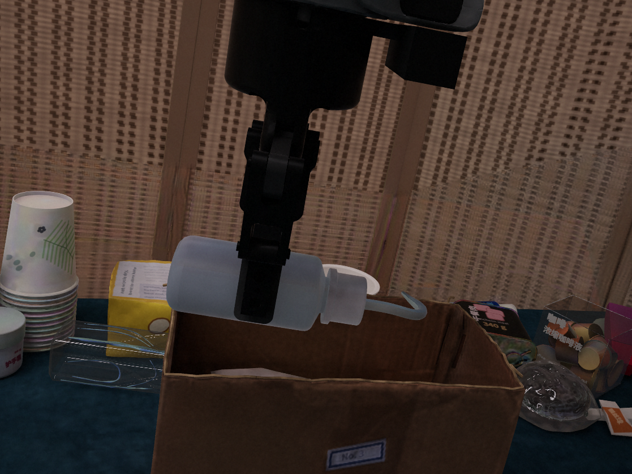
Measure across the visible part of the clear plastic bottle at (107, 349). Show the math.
Real size ~ 5.6 cm
Opposite edges: (102, 386), (111, 325)
Apparent size = sqrt((111 - 102)**2 + (386 - 325)**2) = 62 px
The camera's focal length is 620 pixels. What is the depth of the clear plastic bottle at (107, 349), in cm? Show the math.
Distance from the camera = focal length * real size / apparent size = 620 * 5.6 / 62 = 56.0 cm
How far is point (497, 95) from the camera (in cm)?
131.1
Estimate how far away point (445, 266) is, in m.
1.435
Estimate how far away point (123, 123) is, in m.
1.271
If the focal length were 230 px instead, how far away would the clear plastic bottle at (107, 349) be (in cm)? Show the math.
Distance from the camera = focal length * real size / apparent size = 230 * 5.6 / 62 = 20.8 cm
